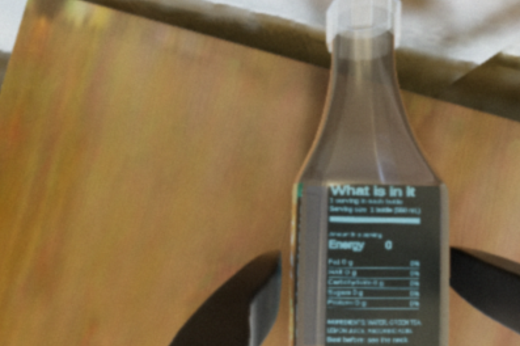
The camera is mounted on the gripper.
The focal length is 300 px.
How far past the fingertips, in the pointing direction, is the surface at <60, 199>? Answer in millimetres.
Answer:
33
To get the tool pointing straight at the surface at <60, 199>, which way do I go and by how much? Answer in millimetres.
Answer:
170 left, 25 up
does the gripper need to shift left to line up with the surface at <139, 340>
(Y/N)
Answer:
Y
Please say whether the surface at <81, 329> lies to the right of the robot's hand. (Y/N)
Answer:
N
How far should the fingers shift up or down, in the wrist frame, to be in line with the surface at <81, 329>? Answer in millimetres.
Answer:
50 down
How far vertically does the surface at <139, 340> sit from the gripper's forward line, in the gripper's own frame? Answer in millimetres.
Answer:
56 down
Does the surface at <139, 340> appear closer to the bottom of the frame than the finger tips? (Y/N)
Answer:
Y
